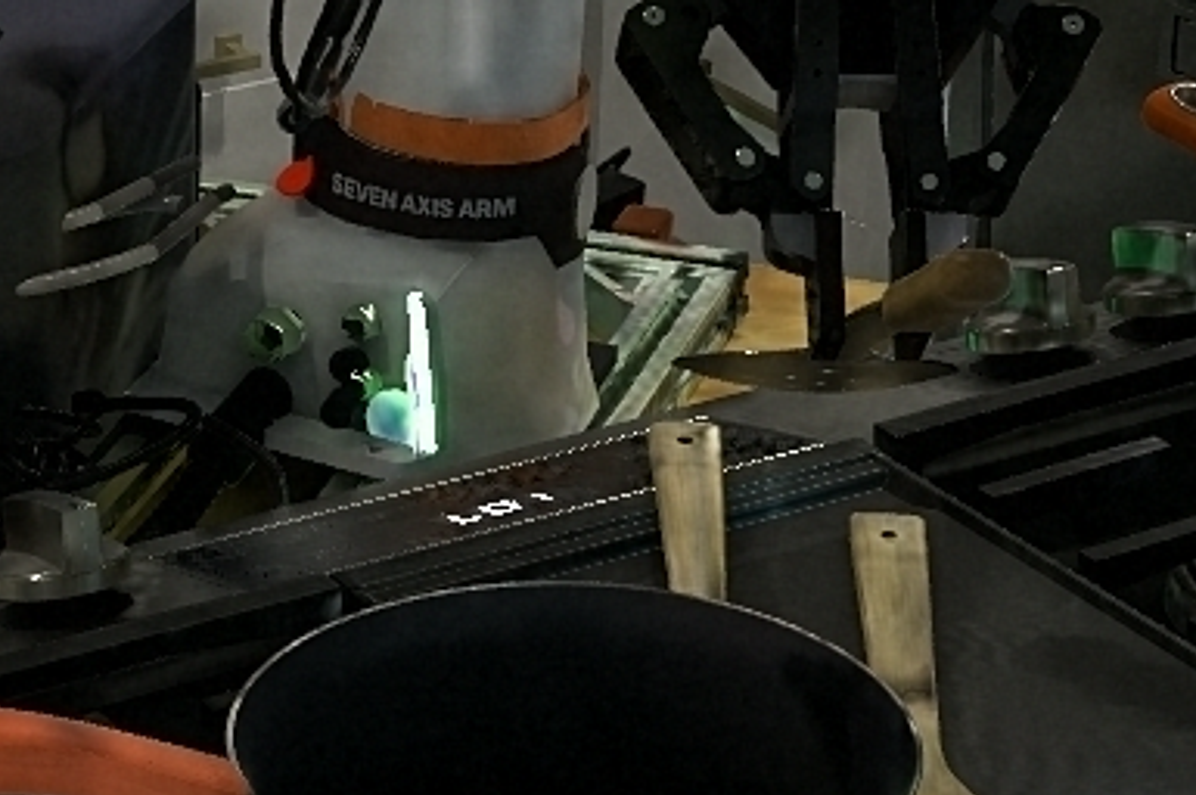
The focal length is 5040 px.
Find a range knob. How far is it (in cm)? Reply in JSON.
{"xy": [69, 541], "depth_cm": 178.9}
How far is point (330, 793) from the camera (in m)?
1.468
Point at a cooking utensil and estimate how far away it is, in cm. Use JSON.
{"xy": [967, 277], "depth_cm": 121.3}
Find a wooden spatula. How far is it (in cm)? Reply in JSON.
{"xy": [684, 501], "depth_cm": 182.0}
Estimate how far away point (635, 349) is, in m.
2.443
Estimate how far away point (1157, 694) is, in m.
1.718
